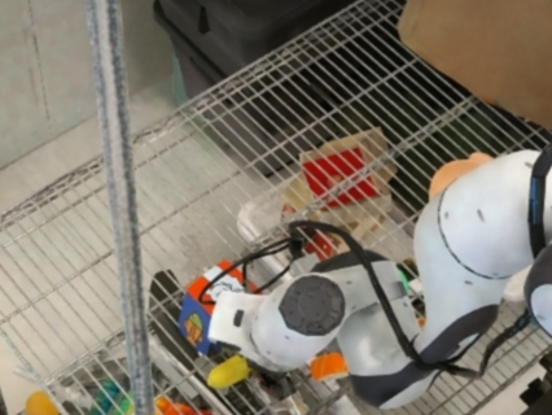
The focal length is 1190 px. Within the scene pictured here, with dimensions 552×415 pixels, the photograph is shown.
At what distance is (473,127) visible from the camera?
2.330 metres

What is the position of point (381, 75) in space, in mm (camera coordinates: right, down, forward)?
(213, -265, 2403)

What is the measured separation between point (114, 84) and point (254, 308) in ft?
2.117

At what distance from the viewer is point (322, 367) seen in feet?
5.294

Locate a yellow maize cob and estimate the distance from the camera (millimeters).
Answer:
(232, 368), 1602 millimeters

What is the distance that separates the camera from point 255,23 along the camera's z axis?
7.162 ft

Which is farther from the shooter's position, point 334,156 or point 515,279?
point 515,279

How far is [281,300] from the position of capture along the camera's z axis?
131.4cm

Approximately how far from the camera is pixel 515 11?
6.060 feet

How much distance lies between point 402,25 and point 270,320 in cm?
83.1

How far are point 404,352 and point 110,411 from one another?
860mm

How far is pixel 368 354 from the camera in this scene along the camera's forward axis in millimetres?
1343

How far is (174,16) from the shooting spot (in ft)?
8.191

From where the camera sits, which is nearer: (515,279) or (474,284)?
(474,284)

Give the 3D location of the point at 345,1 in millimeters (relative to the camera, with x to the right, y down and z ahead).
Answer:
(136, -403, 2346)

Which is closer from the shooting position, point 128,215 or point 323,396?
point 128,215

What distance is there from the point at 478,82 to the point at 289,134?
2.375 ft

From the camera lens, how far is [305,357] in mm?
1361

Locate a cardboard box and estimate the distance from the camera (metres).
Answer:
[481, 48], 1.908 metres
